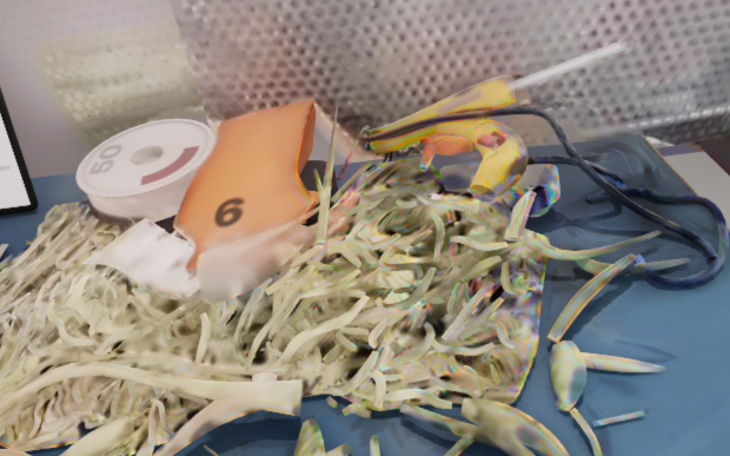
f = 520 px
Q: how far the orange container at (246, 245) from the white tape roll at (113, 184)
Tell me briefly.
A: roughly 5.6 inches
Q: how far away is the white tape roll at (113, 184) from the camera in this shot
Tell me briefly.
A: 15.2 inches, roughly.
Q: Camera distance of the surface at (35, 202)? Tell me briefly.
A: Roughly 18.4 inches from the viewpoint.
